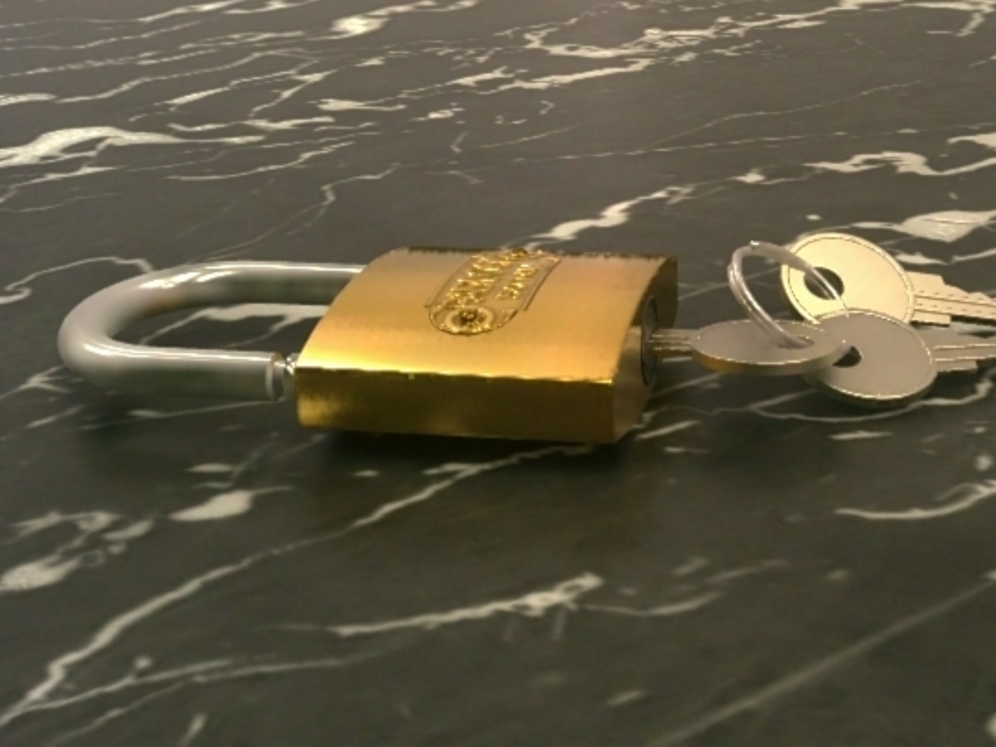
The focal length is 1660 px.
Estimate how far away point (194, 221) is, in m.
0.299
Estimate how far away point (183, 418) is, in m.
0.216
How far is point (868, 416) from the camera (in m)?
0.214
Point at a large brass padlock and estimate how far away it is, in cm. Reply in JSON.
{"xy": [459, 354], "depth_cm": 20.1}
